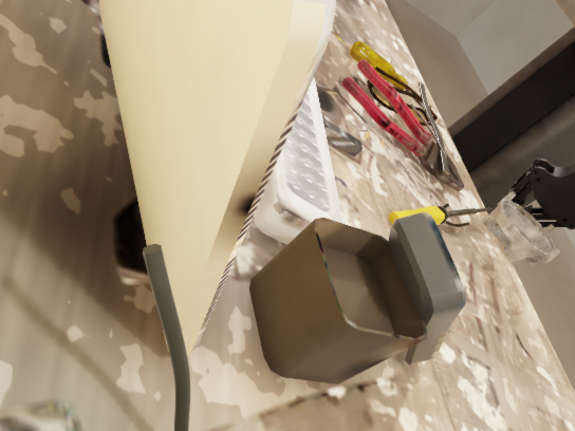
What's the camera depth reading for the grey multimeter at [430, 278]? around 46.5 centimetres
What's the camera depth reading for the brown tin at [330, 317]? around 42.9 centimetres
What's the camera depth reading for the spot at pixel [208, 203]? around 29.2 centimetres
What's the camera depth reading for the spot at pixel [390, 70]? around 94.4 centimetres
